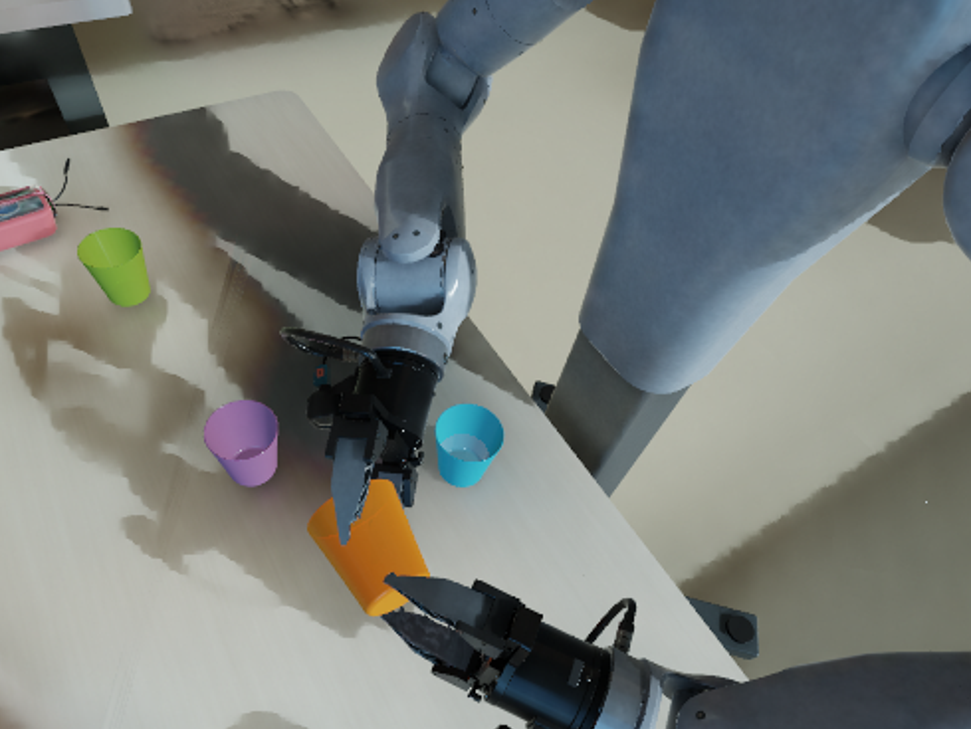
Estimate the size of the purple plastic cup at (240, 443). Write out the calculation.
True span ≈ 9.4 cm
Endpoints: (240, 400), (240, 484)
Span in the image = 484 − 400 = 84 px
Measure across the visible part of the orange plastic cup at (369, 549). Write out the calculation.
True span ≈ 6.5 cm
Endpoints: (333, 568), (411, 529)
Span in the image = √((411 − 333)² + (568 − 529)²) = 87 px
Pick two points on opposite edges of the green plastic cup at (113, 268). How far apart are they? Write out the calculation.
True span ≈ 10.0 cm
Endpoints: (105, 227), (120, 304)
Span in the image = √((120 − 105)² + (304 − 227)²) = 78 px
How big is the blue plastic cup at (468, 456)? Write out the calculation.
True span ≈ 9.6 cm
Endpoints: (468, 404), (468, 487)
Span in the image = 487 − 404 = 83 px
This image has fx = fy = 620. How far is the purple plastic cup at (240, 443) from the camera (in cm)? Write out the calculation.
Distance from the camera = focal length × true span ÷ span in the image = 620 × 9.4 ÷ 84 = 69.4 cm
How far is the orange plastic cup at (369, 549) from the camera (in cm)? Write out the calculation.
Distance from the camera = focal length × true span ÷ span in the image = 620 × 6.5 ÷ 87 = 46.3 cm
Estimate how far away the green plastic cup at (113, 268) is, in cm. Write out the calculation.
Distance from the camera = focal length × true span ÷ span in the image = 620 × 10.0 ÷ 78 = 79.5 cm
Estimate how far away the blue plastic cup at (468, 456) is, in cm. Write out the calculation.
Distance from the camera = focal length × true span ÷ span in the image = 620 × 9.6 ÷ 83 = 71.7 cm
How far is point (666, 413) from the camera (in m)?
0.767
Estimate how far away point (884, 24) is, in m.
0.339
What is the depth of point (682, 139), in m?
0.480
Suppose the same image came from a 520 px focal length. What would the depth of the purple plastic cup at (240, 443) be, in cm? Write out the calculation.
Distance from the camera = focal length × true span ÷ span in the image = 520 × 9.4 ÷ 84 = 58.2 cm
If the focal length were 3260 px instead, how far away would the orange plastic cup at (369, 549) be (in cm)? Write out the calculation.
Distance from the camera = focal length × true span ÷ span in the image = 3260 × 6.5 ÷ 87 = 243.6 cm
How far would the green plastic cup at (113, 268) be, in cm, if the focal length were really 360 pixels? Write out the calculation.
Distance from the camera = focal length × true span ÷ span in the image = 360 × 10.0 ÷ 78 = 46.2 cm
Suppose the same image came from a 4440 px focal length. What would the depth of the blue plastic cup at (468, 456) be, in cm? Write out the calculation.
Distance from the camera = focal length × true span ÷ span in the image = 4440 × 9.6 ÷ 83 = 513.5 cm
